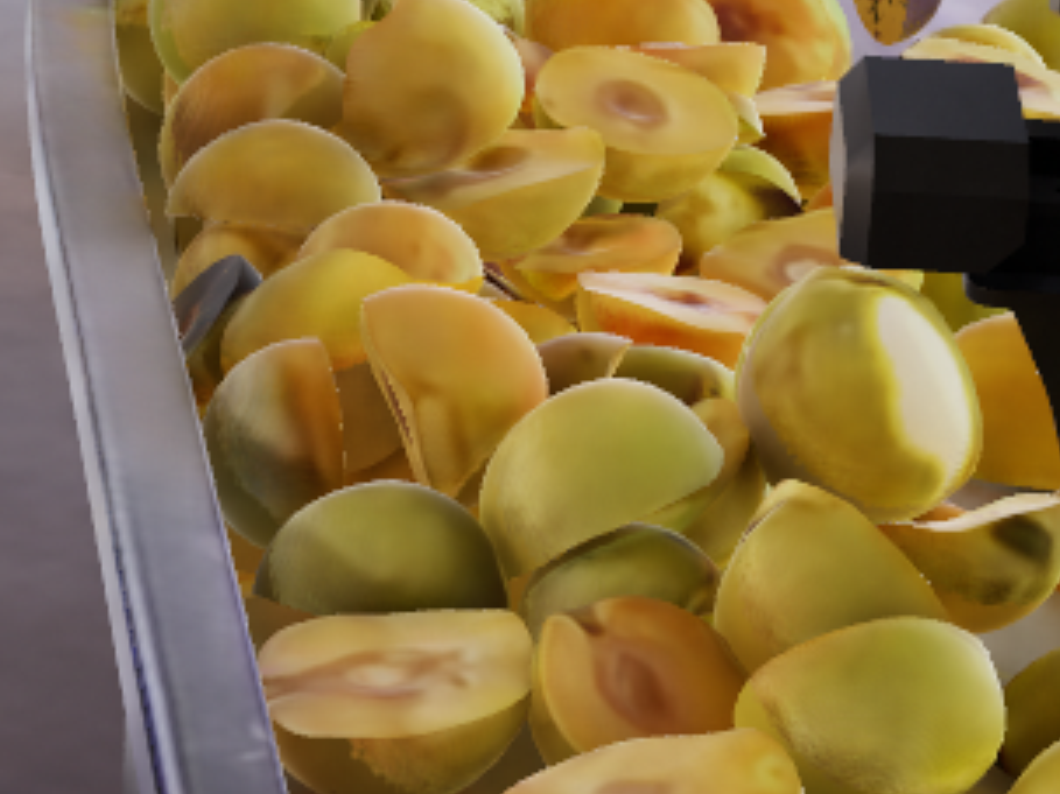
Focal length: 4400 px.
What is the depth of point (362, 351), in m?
1.171
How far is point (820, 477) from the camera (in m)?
1.134
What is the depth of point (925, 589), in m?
1.054
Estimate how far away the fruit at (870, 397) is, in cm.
114.9
